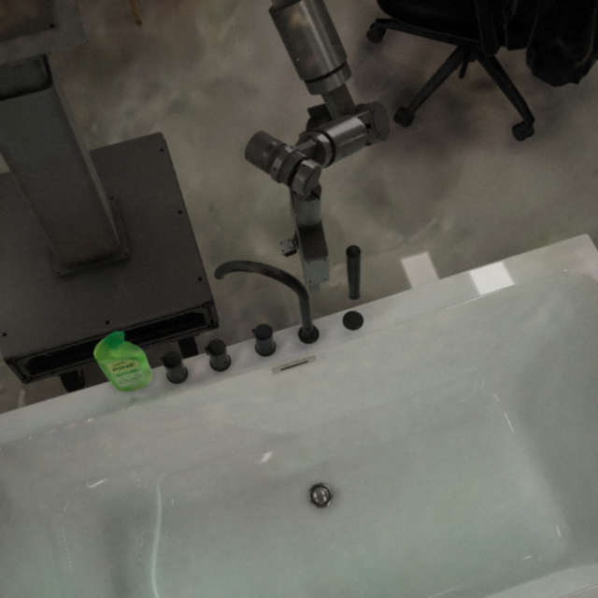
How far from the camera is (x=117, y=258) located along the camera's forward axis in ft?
7.328

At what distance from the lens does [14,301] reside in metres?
2.201

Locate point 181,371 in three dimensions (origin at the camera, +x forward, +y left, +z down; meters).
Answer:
(1.914, 0.248, 0.153)

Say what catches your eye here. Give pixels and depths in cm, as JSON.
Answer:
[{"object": "knob", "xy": [171, 367], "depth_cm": 187.9}, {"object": "green bottle", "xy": [135, 375], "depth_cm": 189.0}, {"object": "hand shower", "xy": [351, 249], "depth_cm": 172.9}, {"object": "black faucet spout", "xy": [247, 264], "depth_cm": 175.4}]

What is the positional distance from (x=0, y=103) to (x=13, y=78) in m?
0.059

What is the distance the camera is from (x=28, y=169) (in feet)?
6.107

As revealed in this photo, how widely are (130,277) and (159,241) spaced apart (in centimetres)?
11.8

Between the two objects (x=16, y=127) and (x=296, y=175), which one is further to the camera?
(x=16, y=127)

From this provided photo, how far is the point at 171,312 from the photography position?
2192 millimetres

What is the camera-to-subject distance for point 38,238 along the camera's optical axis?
2.278 m

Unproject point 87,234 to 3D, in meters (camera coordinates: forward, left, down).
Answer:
(2.131, 0.497, -0.150)

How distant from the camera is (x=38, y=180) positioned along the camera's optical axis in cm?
190.3

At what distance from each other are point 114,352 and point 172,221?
599mm

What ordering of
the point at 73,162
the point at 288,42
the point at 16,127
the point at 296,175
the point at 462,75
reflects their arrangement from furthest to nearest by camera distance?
the point at 462,75 → the point at 73,162 → the point at 16,127 → the point at 288,42 → the point at 296,175

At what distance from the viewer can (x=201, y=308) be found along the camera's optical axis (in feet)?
7.292

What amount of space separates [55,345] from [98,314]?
0.124 metres

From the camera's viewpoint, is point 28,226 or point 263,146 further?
point 28,226

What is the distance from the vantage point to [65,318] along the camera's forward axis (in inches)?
85.74
